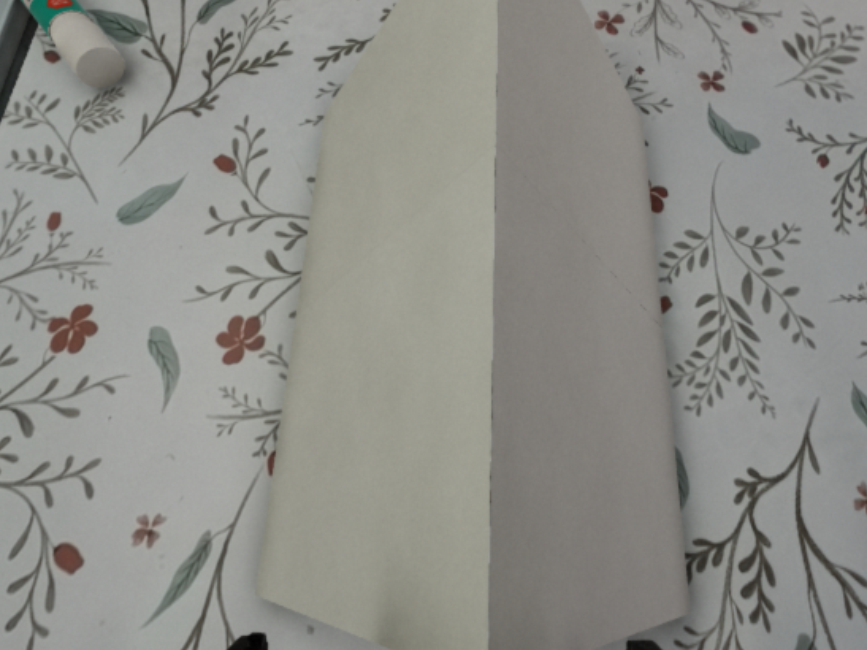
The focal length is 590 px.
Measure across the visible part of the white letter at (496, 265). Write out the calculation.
True size ≈ 13.1 cm
Edges: (299, 284), (655, 250)
Apparent size = sqrt((655 - 299)^2 + (284 - 250)^2) = 358 px
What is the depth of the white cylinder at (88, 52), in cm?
24.9
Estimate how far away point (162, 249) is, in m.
0.234
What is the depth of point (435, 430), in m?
0.115
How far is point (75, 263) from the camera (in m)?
0.232
